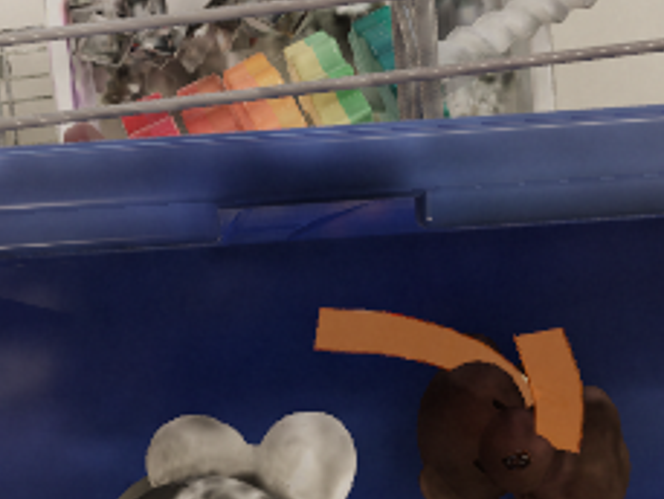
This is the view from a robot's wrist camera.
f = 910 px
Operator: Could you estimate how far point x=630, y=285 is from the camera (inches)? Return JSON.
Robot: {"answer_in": 9.9}
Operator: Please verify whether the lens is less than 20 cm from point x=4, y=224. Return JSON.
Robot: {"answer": true}
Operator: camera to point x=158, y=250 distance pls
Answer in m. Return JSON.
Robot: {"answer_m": 0.231}
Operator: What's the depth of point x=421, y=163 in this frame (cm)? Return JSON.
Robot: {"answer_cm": 10.5}
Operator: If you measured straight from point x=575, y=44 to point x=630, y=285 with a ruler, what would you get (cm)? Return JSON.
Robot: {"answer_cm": 78.8}
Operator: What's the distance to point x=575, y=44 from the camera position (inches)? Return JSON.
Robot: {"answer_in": 39.0}
